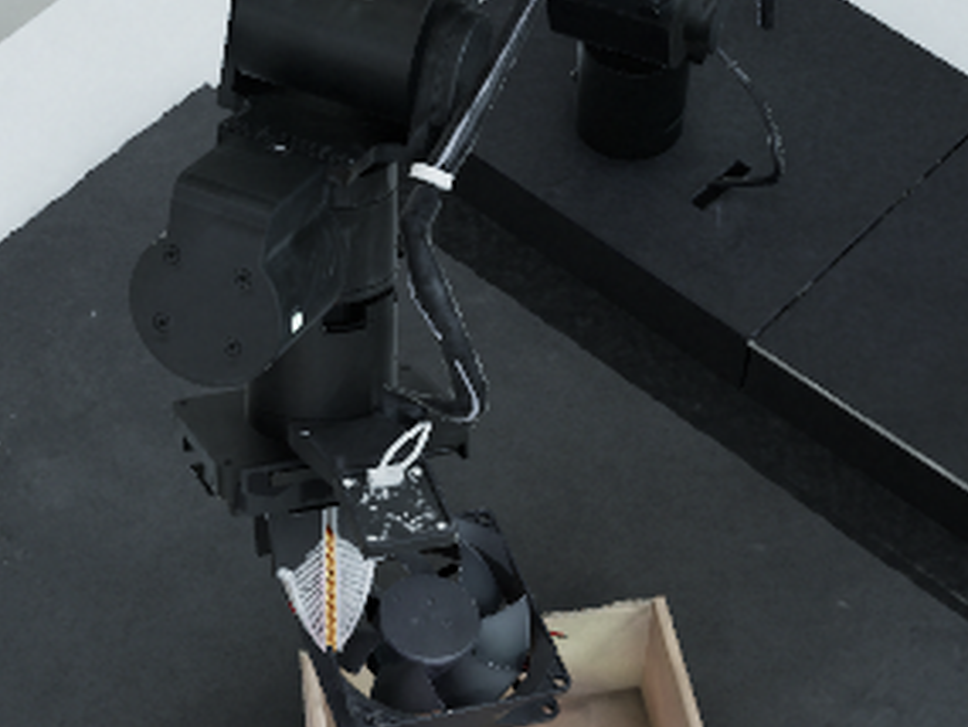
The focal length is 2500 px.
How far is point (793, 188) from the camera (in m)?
1.36
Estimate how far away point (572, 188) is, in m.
1.37
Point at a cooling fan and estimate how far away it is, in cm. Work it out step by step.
Location: (405, 647)
Endpoints: (323, 689), (536, 604)
Apparent size = √((536 − 323)² + (689 − 604)²) = 229 px
Real size ≈ 9.6 cm
Depth = focal length × real size / apparent size = 2500 × 9.6 / 229 = 104.8 cm
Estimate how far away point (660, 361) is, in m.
1.36
